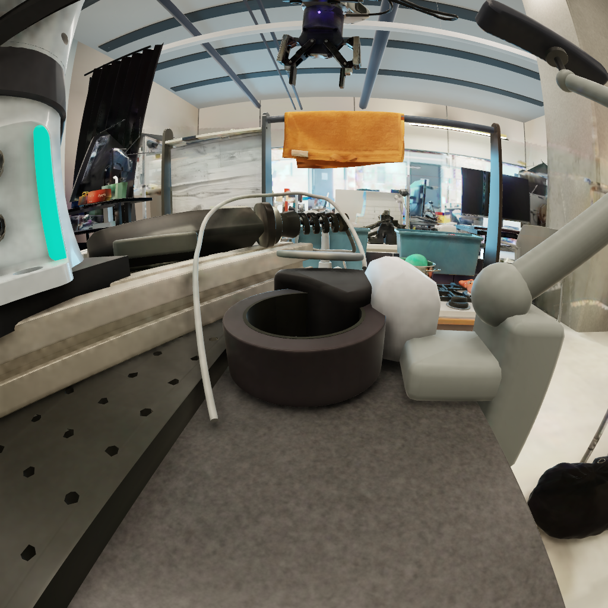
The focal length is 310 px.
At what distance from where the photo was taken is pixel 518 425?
124 mm

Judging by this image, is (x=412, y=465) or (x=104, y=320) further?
(x=104, y=320)

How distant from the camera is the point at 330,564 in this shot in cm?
6.3

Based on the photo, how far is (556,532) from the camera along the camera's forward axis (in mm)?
459

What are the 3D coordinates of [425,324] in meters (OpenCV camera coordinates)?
(0.065, 0.011, 0.154)

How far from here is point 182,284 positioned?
6.97 inches

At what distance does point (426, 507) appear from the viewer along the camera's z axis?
0.261ft

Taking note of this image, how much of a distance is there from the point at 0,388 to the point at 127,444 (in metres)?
0.073

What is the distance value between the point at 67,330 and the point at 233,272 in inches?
4.81

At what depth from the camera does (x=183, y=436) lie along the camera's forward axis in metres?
0.114

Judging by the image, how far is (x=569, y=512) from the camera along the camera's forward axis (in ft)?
1.529

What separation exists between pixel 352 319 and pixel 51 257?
0.171 meters

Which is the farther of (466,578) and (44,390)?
(44,390)

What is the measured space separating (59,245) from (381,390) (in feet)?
0.614

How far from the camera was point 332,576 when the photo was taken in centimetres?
5.9

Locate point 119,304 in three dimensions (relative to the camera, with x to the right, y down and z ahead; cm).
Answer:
(-9.7, 0.0, 14.1)

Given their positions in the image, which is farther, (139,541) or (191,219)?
(191,219)
